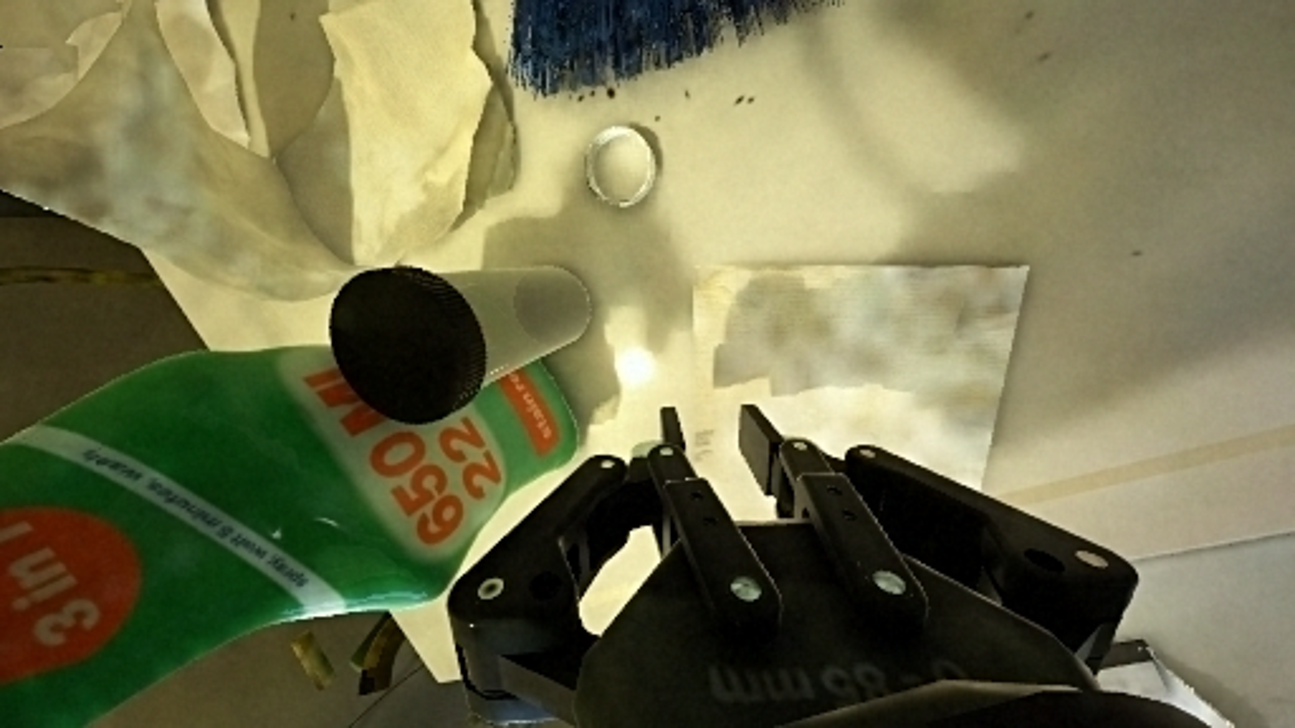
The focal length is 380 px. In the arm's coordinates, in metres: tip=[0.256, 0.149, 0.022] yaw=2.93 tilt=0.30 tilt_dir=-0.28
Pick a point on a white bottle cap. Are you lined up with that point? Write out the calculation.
White bottle cap: at (618, 175)
Going straight down, the gripper lands at: (713, 391)
Error right in the picture ≈ -0.050 m
Error up in the picture ≈ 0.110 m
Picture right, in the arm's axes = (cos(yaw), sin(yaw)) = (cos(2.93), sin(2.93)) = (-0.978, 0.210)
Picture up, in the arm's axes = (-sin(yaw), cos(yaw)) = (-0.210, -0.978)
Move = error right * picture right + error up * picture up = -0.050 * (-0.978, 0.210) + 0.110 * (-0.210, -0.978) = (0.026, -0.118) m
New position = tip + move = (0.256, 0.149) + (0.026, -0.118) = (0.282, 0.031) m
Length of the move = sqrt(0.026^2 + (-0.118)^2) = 0.121 m
Lined up (within 0.02 m)? 0.121 >= 0.02, so no
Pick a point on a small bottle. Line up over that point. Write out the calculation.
Small bottle: at (557, 317)
Going straight down, the gripper lands at: (713, 391)
Error right in the picture ≈ -0.068 m
Error up in the picture ≈ 0.046 m
Picture right, in the arm's axes = (cos(yaw), sin(yaw)) = (cos(2.93), sin(2.93)) = (-0.978, 0.210)
Picture up, in the arm's axes = (-sin(yaw), cos(yaw)) = (-0.210, -0.978)
Move = error right * picture right + error up * picture up = -0.068 * (-0.978, 0.210) + 0.046 * (-0.210, -0.978) = (0.057, -0.059) m
New position = tip + move = (0.256, 0.149) + (0.057, -0.059) = (0.313, 0.090) m
Length of the move = sqrt(0.057^2 + (-0.059)^2) = 0.082 m
Lined up to begin with (within 0.02 m)? 0.082 >= 0.02, so no
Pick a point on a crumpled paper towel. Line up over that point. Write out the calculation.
Crumpled paper towel: at (400, 147)
Going straight down, the gripper lands at: (713, 391)
Error right in the picture ≈ -0.178 m
Error up in the picture ≈ 0.133 m
Picture right, in the arm's axes = (cos(yaw), sin(yaw)) = (cos(2.93), sin(2.93)) = (-0.978, 0.210)
Picture up, in the arm's axes = (-sin(yaw), cos(yaw)) = (-0.210, -0.978)
Move = error right * picture right + error up * picture up = -0.178 * (-0.978, 0.210) + 0.133 * (-0.210, -0.978) = (0.146, -0.167) m
New position = tip + move = (0.256, 0.149) + (0.146, -0.167) = (0.402, -0.018) m
Length of the move = sqrt(0.146^2 + (-0.167)^2) = 0.222 m
Lined up to begin with (within 0.02 m)? 0.222 >= 0.02, so no
